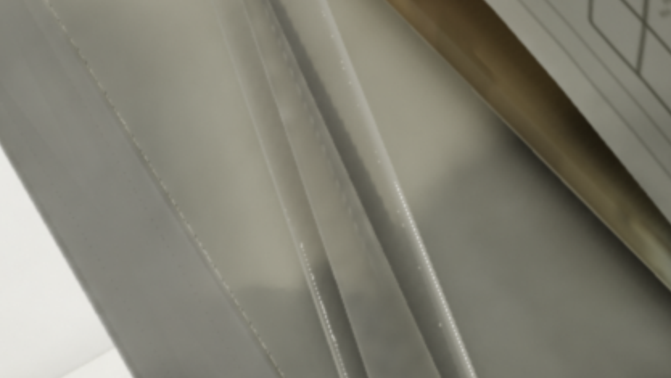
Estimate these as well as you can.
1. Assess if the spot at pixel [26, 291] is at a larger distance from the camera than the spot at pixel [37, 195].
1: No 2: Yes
2
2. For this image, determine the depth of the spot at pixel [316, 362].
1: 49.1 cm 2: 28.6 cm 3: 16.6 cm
3
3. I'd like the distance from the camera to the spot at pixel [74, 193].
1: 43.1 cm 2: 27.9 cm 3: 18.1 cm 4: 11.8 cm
3
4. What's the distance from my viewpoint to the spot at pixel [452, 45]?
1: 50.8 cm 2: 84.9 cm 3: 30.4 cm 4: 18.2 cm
4
